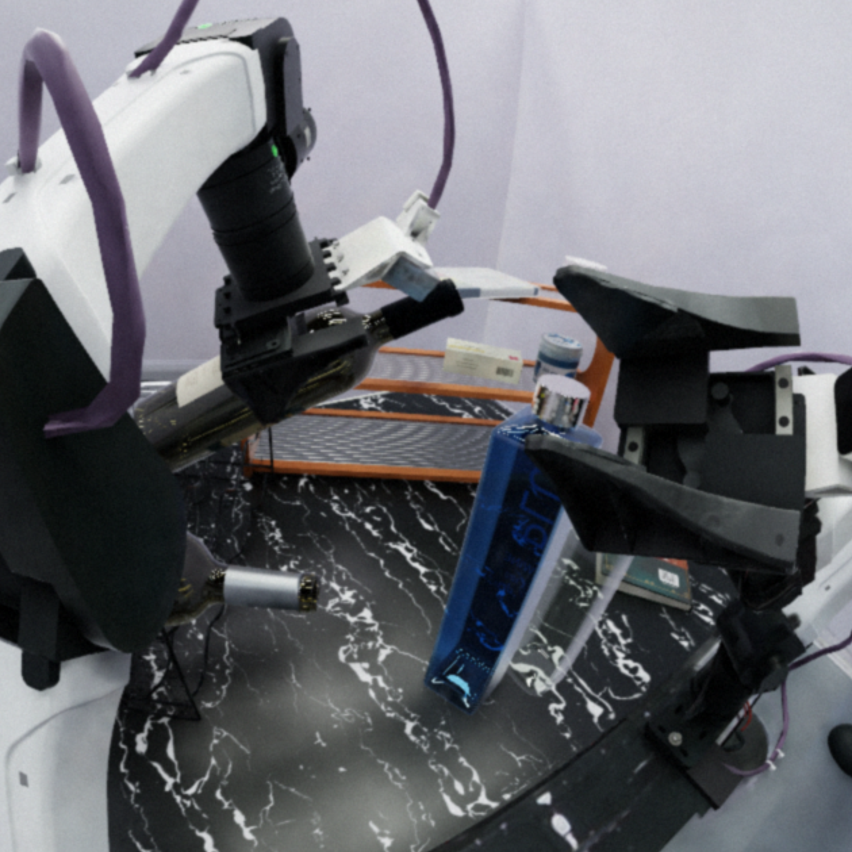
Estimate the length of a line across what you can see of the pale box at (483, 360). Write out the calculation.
Real size ≈ 11.0 cm
Edge pixels: (445, 354), (521, 367)
Size in pixels = sqrt((521 - 445)^2 + (367 - 354)^2) = 77 px
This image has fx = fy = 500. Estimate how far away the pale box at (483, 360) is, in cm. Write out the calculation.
Distance from the camera = focal length * real size / size in pixels = 500 * 11.0 / 77 = 71.4 cm
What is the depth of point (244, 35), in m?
0.15
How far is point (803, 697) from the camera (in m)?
0.42
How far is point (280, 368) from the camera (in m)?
0.34
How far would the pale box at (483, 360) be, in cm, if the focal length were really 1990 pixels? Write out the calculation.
Distance from the camera = focal length * real size / size in pixels = 1990 * 11.0 / 77 = 284.3 cm
